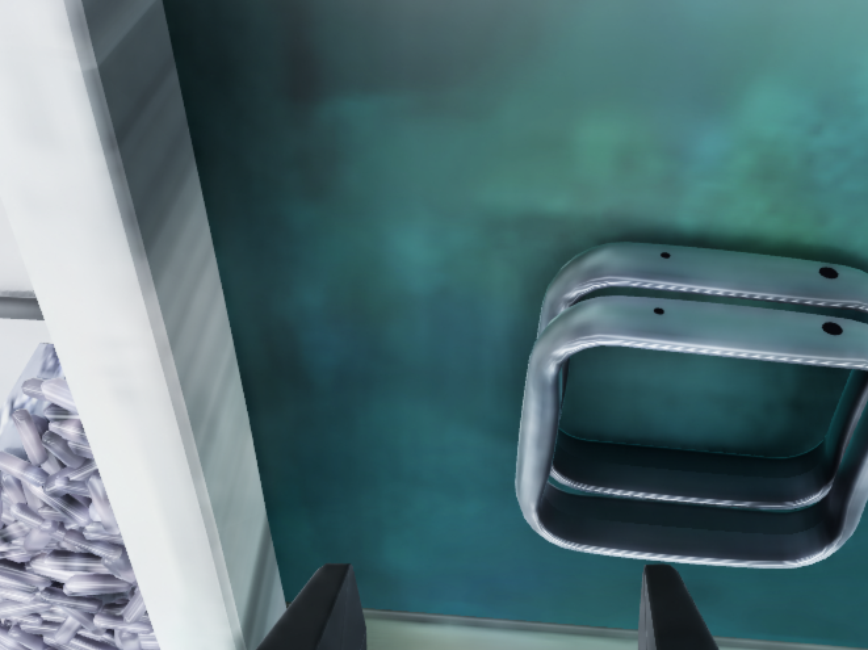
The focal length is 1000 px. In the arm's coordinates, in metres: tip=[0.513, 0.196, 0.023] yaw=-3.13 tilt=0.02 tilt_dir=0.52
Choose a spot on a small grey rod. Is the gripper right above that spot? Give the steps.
Small grey rod: at (3, 307)
Where the gripper would land: (518, 373)
Gap right in the picture ~ -0.061 m
Gap up in the picture ~ 0.017 m
Picture right, in the arm's axes = (cos(yaw), sin(yaw)) = (cos(-3.13), sin(-3.13)) = (-1.000, -0.012)
Picture up, in the arm's axes = (-sin(yaw), cos(yaw)) = (0.012, -1.000)
Move = gap right * picture right + gap up * picture up = -0.061 * (-1.000, -0.012) + 0.017 * (0.012, -1.000) = (0.061, -0.016) m
Goal = tip + move = (0.513, 0.196) + (0.061, -0.016) = (0.574, 0.180) m
Distance to move = sqrt(0.061**2 + (-0.016)**2) = 0.063 m
Lined up (within 0.02 m)? 0.063 >= 0.02, so no
